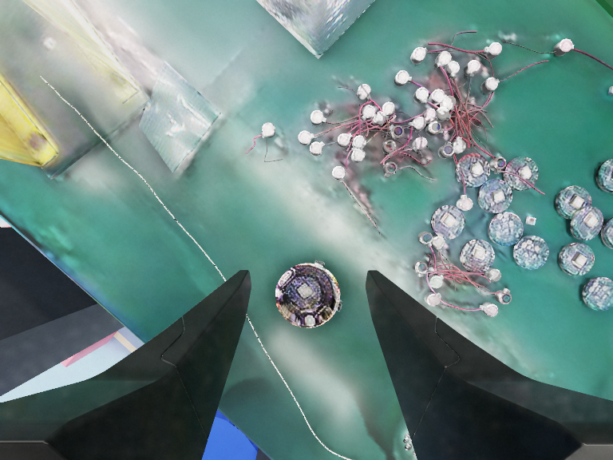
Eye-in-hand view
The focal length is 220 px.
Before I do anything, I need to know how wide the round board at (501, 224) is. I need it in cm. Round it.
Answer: approximately 2 centimeters
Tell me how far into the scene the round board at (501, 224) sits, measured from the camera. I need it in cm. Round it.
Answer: approximately 14 centimeters
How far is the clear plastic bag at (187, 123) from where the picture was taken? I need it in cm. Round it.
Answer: approximately 13 centimeters
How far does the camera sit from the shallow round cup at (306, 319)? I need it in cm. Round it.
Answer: approximately 14 centimeters
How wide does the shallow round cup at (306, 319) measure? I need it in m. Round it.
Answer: approximately 0.04 meters
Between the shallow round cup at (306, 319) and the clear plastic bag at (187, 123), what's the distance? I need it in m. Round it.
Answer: approximately 0.14 meters
